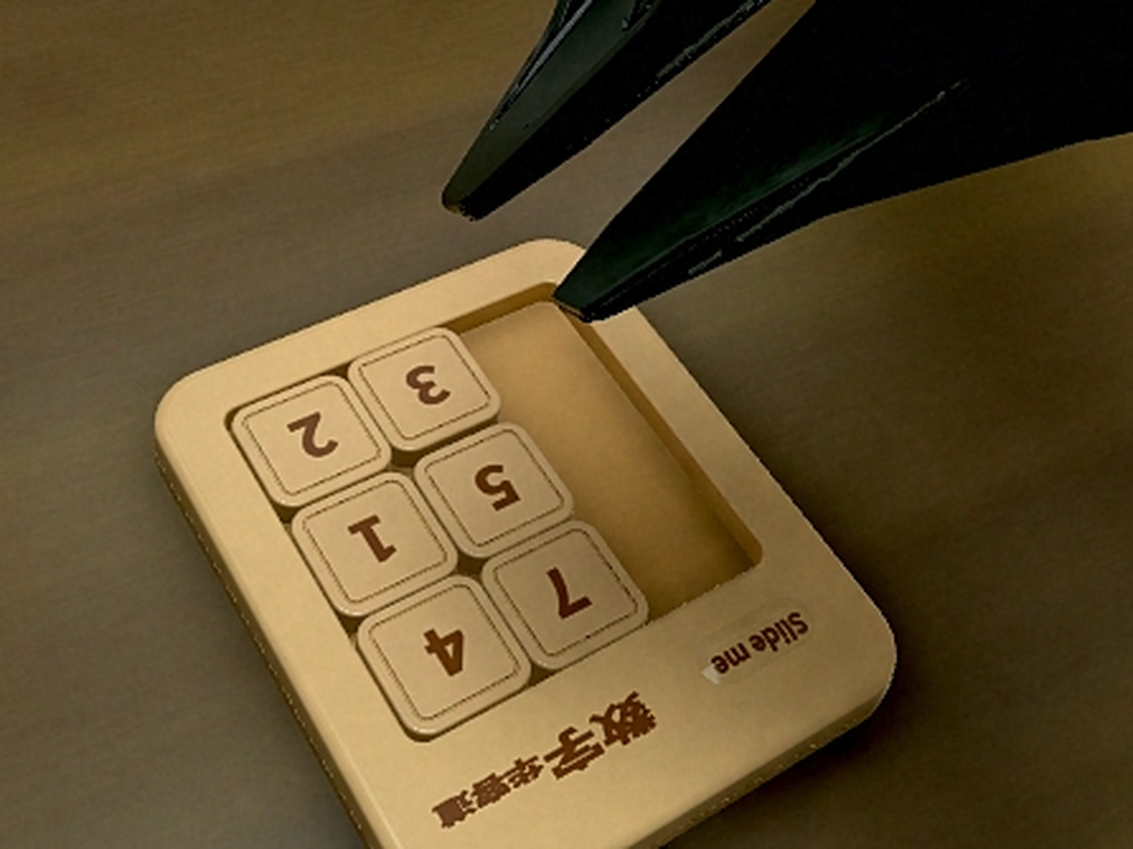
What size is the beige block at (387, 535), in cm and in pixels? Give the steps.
True span ≈ 2.8 cm
Endpoints: (315, 578), (431, 511)
Apparent span = √((431 − 315)² + (578 − 511)²) = 134 px
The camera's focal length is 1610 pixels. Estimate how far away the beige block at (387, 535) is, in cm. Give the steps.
Distance from the camera = focal length × true span ÷ apparent span = 1610 × 2.8 ÷ 134 = 33.6 cm
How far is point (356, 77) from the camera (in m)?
0.439
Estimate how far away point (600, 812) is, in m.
0.299
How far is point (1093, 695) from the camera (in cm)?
34.4
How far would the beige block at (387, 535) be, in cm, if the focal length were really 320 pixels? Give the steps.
Distance from the camera = focal length × true span ÷ apparent span = 320 × 2.8 ÷ 134 = 6.7 cm
